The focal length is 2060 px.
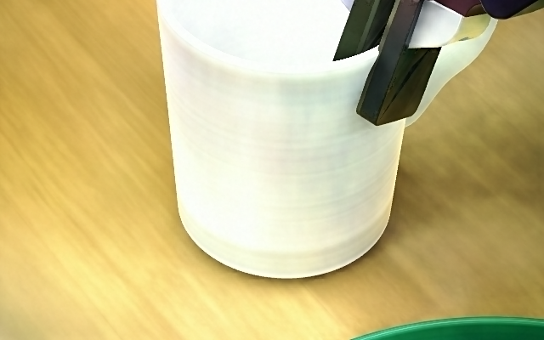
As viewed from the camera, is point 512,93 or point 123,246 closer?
point 123,246

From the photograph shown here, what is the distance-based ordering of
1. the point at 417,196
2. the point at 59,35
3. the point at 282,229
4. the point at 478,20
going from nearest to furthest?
the point at 478,20 < the point at 282,229 < the point at 417,196 < the point at 59,35

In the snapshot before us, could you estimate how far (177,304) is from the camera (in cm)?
58.0

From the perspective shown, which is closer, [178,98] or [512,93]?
[178,98]

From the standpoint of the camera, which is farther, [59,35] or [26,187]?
[59,35]

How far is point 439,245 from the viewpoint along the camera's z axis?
1.960ft

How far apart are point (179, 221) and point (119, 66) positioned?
0.07m

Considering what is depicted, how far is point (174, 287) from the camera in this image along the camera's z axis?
1.919ft

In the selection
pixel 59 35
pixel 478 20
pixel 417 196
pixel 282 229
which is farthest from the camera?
pixel 59 35

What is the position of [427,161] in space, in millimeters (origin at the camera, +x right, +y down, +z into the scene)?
(47, -3, 623)

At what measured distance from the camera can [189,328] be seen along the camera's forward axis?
574mm

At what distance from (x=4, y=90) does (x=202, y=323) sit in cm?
11.7

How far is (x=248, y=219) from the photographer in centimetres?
56.9

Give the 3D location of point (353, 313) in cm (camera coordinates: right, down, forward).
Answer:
(2.3, 4.0, 57.8)

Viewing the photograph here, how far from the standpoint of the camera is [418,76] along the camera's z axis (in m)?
0.54

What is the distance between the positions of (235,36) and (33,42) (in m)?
0.09

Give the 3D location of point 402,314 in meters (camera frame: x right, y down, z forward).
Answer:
(0.037, 0.041, 0.578)

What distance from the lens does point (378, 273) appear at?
0.59 m

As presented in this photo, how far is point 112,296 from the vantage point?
582mm

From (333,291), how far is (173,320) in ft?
0.15

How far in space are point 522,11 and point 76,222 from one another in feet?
0.54

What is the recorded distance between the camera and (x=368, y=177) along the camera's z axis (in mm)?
566

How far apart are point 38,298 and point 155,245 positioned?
3.8 centimetres
